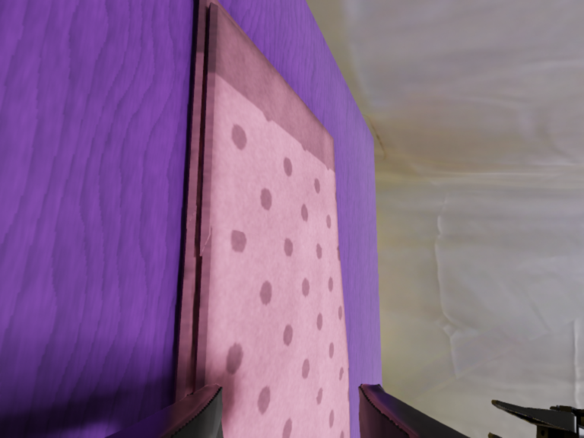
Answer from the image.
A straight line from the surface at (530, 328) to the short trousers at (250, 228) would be 660 mm long.
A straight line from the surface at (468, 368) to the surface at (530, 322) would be 142 mm long.
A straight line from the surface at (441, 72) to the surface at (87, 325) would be 324 mm long.
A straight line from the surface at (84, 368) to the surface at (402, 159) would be 510 mm long.
